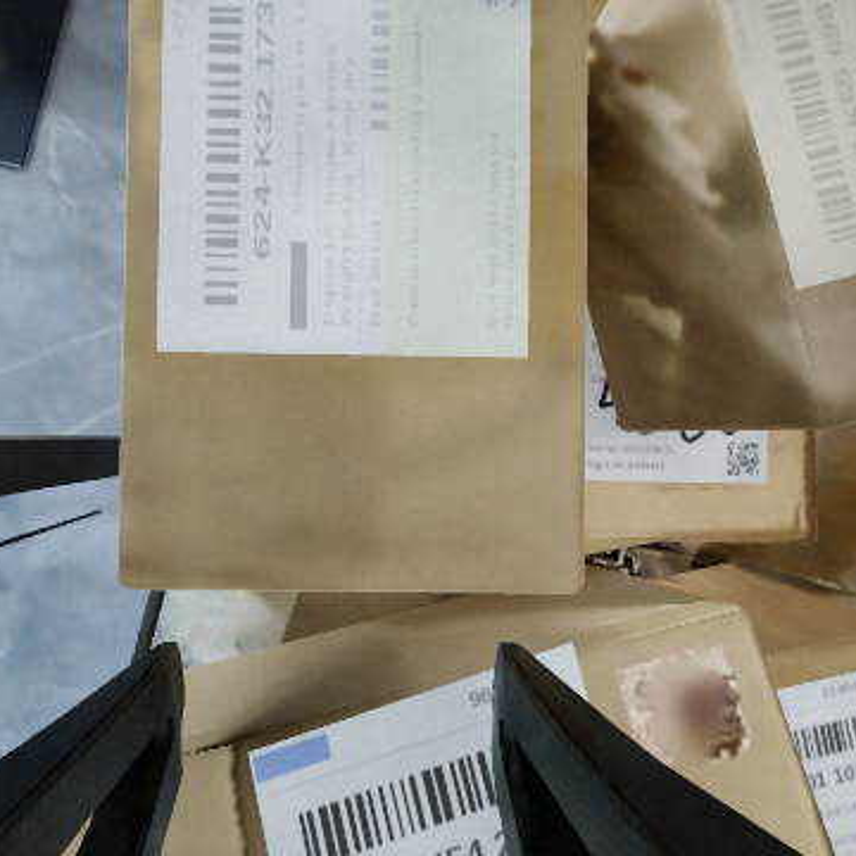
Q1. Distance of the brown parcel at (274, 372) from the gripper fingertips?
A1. 58 millimetres

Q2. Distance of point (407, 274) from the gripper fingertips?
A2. 77 millimetres

